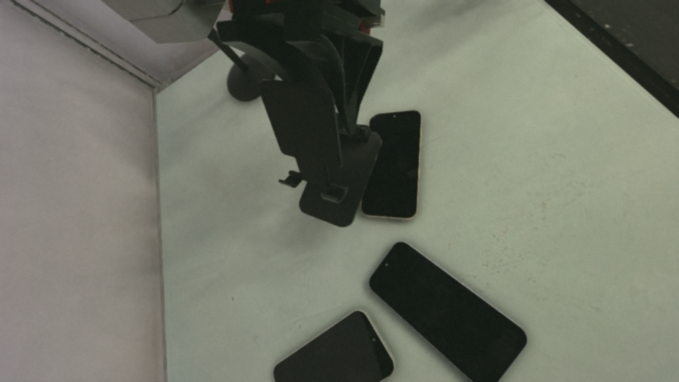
Query: Which has more distance from the camera: the point at [313, 157] or the point at [370, 147]? Answer in a sentence.
Result: The point at [370, 147] is the more distant one.
Query: please estimate depth for the black folding phone stand near [343, 159]
In millimeters, please. Tell me briefly.
Result: Close to 255 mm.
Query: What distance is the point at [321, 215] from the camera at? In millimeters, please. Tell me briefly.
Result: 246 mm, roughly.
Query: The point at [417, 272] or the point at [302, 61], farther from camera? Tell me briefly.
Result: Looks like the point at [417, 272].
